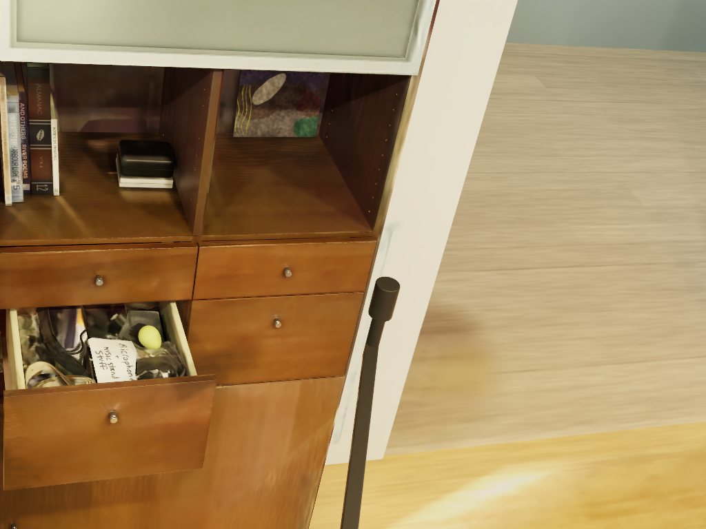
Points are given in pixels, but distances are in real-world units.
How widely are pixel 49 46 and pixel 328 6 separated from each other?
0.44 meters

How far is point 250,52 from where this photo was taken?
1.69 m

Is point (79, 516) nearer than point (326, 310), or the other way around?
point (326, 310)

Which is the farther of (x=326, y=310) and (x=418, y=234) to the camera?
(x=418, y=234)

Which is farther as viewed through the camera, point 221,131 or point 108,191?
point 221,131

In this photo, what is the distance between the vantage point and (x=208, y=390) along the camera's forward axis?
180.3 cm

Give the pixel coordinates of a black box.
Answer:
(144, 165)

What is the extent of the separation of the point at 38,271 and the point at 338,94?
73.1cm

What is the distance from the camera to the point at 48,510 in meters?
2.18

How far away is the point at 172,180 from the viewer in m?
2.00

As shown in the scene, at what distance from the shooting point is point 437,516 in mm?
2936

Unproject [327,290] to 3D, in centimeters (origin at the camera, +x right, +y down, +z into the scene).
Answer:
(-5.0, 5.1, 205.1)

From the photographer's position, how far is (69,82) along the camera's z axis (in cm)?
204.4

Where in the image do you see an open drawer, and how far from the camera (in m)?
(117, 418), 1.775 m

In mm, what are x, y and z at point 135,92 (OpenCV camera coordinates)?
(-440, -348, 2102)

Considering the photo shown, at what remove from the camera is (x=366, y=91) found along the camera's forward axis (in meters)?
2.03

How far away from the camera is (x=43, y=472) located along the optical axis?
1.80 m

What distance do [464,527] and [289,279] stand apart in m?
1.24

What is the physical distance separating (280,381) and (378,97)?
2.053 feet
